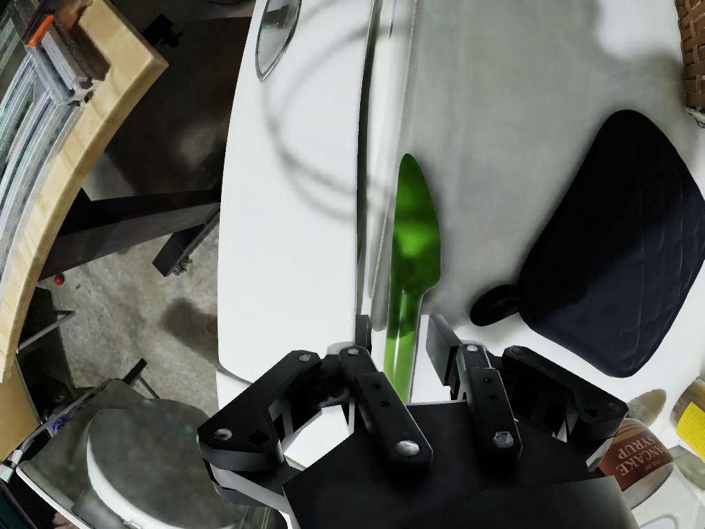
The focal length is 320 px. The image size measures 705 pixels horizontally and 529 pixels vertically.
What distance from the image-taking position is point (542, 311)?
166 mm

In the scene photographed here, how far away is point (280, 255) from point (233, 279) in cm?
5.4

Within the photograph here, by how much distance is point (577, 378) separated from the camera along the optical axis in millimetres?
94

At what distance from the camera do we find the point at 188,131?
38.52 inches

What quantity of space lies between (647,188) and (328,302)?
22.4 cm

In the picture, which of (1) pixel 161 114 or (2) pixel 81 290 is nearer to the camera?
(1) pixel 161 114

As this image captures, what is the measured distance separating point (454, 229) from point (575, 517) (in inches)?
5.69

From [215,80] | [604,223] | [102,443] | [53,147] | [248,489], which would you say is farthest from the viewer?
[215,80]

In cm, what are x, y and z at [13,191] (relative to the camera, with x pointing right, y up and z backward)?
(-34.2, 7.4, -19.2)

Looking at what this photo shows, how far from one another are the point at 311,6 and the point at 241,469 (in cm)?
24.4

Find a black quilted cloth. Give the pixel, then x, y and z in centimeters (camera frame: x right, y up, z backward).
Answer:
(619, 261), at (17.1, 0.2, -15.9)

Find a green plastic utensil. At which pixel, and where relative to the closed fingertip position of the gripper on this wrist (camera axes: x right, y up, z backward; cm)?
(422, 244), offset (0.9, 4.5, 1.6)

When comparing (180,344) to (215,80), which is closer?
(215,80)

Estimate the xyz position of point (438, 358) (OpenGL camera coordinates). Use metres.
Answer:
(0.041, -0.045, -0.146)

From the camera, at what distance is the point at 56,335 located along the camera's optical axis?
3.886ft

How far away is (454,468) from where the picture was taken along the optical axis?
0.067 metres

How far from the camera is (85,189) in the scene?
3.322ft

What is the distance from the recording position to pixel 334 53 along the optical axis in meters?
0.165

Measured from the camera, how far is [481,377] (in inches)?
3.75
